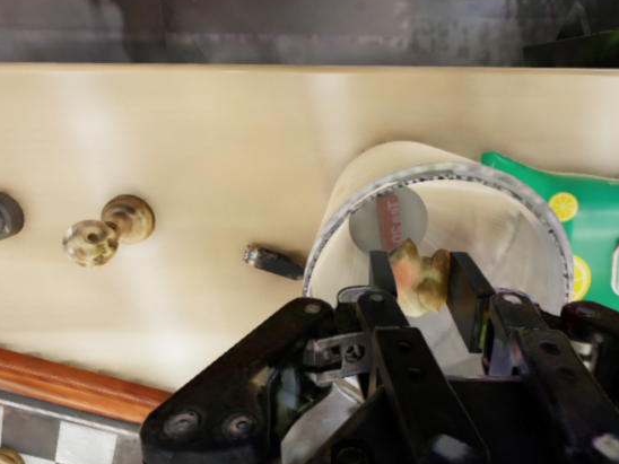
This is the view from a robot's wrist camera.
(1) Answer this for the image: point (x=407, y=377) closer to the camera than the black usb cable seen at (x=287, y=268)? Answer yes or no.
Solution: yes
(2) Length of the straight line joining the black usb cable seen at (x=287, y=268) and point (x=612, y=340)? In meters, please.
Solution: 0.194 m
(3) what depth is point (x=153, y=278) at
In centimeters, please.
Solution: 29.5 cm
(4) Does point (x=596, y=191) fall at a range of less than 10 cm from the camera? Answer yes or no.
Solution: no
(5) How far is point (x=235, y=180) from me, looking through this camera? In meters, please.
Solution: 0.268 m
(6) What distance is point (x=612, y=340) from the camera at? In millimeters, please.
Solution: 102 mm
